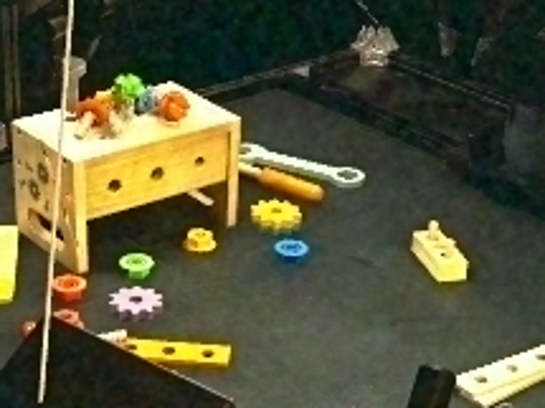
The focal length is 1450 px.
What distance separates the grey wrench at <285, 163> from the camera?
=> 5.6 ft
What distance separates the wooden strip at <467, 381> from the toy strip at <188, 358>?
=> 0.8 ft
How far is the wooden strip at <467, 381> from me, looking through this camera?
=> 4.3 ft
